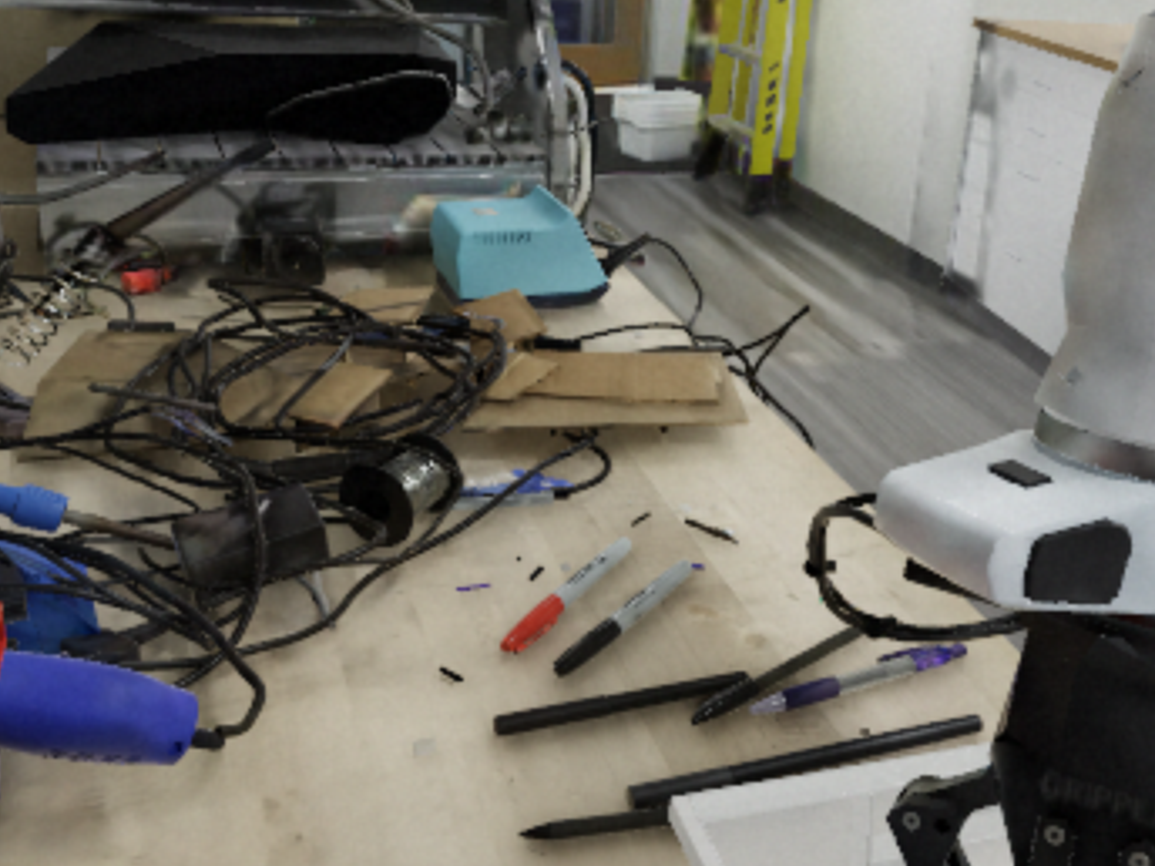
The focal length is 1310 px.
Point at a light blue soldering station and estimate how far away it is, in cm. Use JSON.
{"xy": [538, 263], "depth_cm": 119.1}
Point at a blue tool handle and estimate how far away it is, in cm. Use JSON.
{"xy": [112, 706], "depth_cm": 52.0}
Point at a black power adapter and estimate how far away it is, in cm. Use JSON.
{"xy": [216, 532], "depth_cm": 73.3}
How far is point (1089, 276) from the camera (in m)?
0.38
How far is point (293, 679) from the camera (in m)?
0.68
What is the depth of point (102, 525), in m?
0.75
